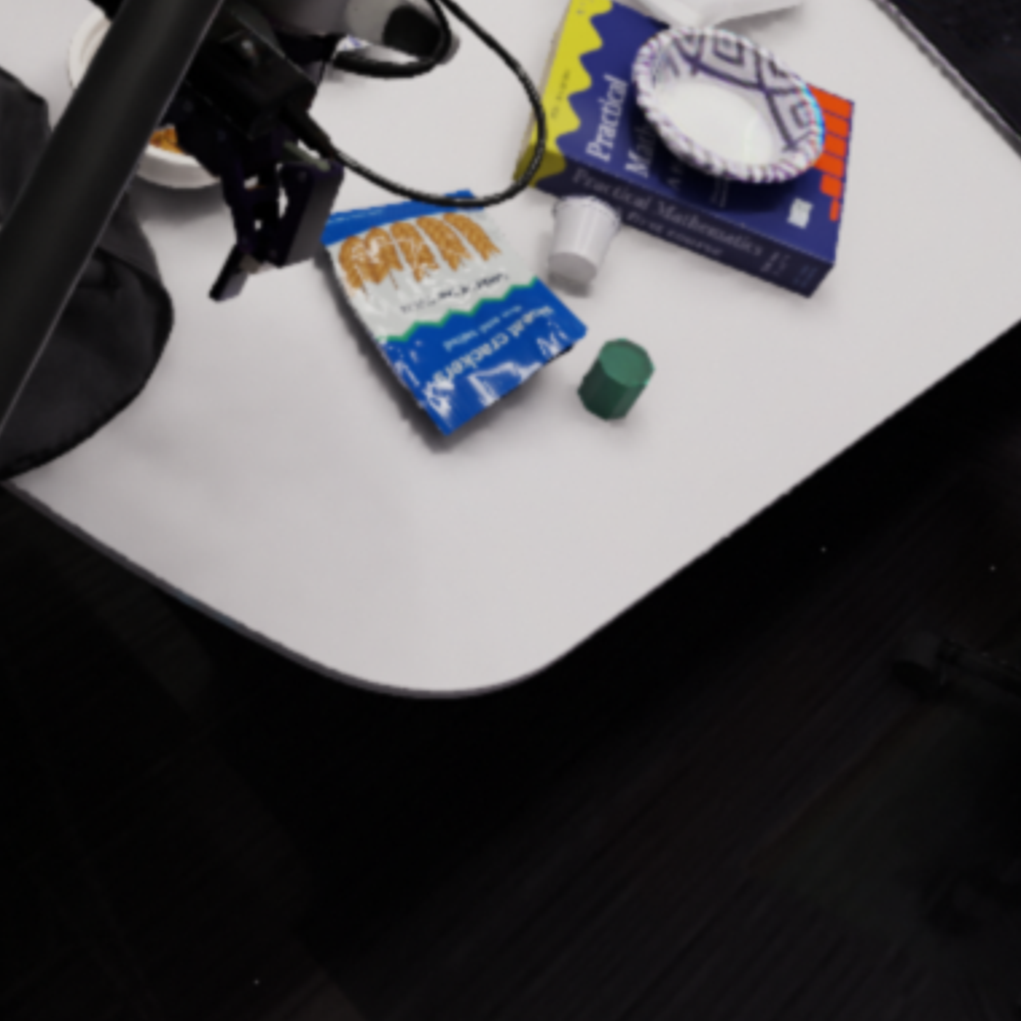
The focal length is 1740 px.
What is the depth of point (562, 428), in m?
1.137
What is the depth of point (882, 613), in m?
2.095
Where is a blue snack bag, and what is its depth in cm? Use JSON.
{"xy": [431, 296], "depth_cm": 113.4}
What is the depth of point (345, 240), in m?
1.139
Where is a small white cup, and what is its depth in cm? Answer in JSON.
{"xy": [579, 221], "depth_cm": 119.7}
